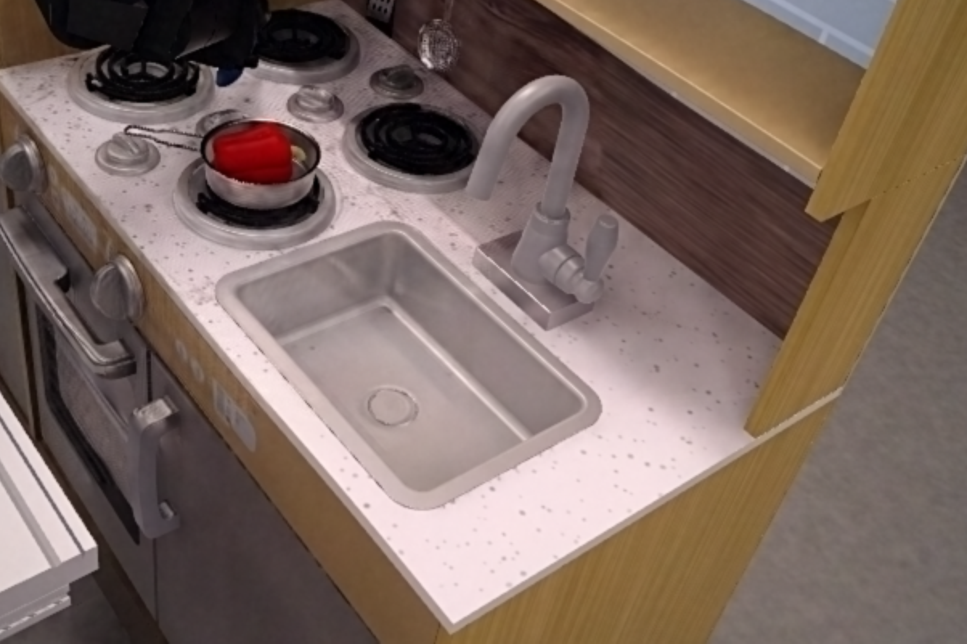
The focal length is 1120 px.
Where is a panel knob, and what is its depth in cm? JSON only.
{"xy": [111, 289], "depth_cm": 90.3}
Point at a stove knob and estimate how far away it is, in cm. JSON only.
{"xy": [137, 150], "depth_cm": 93.4}
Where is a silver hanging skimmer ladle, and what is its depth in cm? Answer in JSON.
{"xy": [429, 42], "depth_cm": 102.2}
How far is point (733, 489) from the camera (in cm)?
83.3
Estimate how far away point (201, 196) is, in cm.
89.4
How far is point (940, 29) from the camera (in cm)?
57.5
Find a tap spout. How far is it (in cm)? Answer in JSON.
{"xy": [508, 116], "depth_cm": 73.7}
